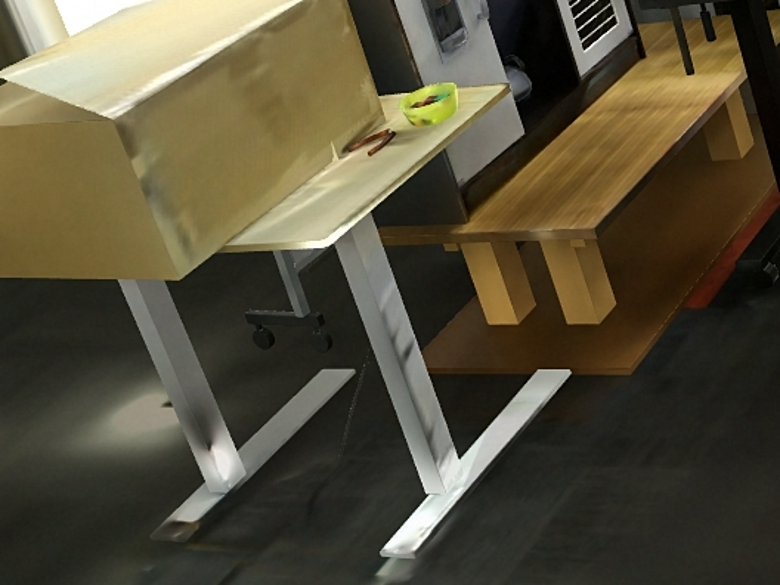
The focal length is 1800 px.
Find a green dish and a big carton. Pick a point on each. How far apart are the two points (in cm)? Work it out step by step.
Green dish: at (435, 111), depth ≈ 356.0 cm
Big carton: at (158, 194), depth ≈ 317.2 cm
Gap in the image plane ≈ 48.4 cm
Depth gap = 356.0 − 317.2 = 38.8 cm
Total distance = √(gap in the image plane² + depth gap²) = √(48.4² + 38.8²) = 62.0 cm
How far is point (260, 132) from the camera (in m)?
3.379
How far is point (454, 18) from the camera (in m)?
4.013
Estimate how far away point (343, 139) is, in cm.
356.6
